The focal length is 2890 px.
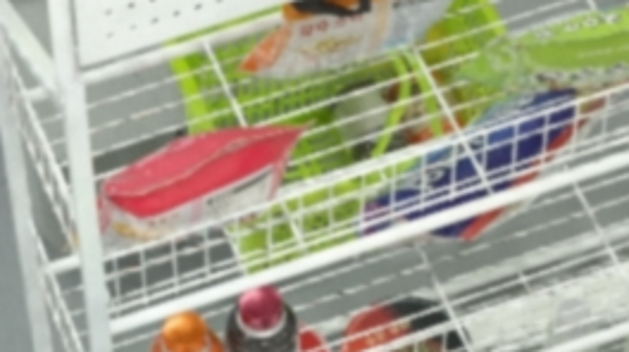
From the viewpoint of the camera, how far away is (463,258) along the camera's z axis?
11.318ft

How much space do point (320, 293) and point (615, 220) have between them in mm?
368

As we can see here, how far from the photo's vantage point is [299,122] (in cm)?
314.4

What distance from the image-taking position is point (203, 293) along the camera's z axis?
2326 mm

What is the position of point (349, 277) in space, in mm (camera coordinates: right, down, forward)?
(41, 120, 3436)

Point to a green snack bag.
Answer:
[518,51]

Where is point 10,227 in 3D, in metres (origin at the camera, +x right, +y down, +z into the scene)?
(-0.367, 0.062, 3.483)

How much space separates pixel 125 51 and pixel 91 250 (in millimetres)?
226

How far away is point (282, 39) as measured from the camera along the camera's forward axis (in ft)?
7.647

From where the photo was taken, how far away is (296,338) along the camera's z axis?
252.3 centimetres

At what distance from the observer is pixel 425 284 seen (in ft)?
11.249

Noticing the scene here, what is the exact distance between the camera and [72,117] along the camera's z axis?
2.056 meters

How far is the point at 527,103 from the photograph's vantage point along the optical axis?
2501 mm
